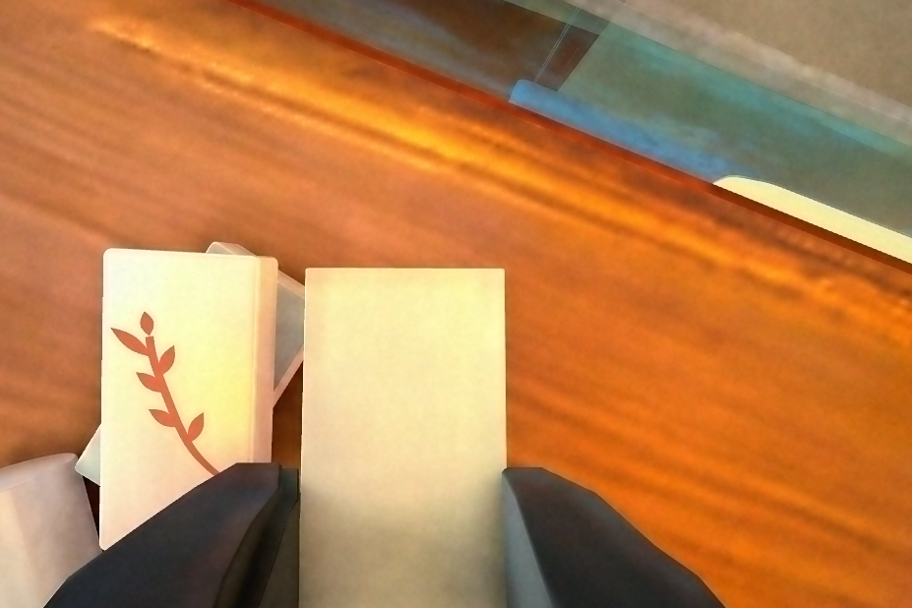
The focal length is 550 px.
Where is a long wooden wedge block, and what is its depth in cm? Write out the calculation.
Location: (400, 330)
Endpoints: (302, 441), (505, 441)
Size in the image = 505 − 302 = 203 px
True size ≈ 2.9 cm
Depth = focal length × true size ÷ size in the image = 550 × 2.9 ÷ 203 = 7.9 cm
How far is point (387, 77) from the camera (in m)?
0.131
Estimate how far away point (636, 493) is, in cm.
13.8
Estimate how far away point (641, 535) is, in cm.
6.1
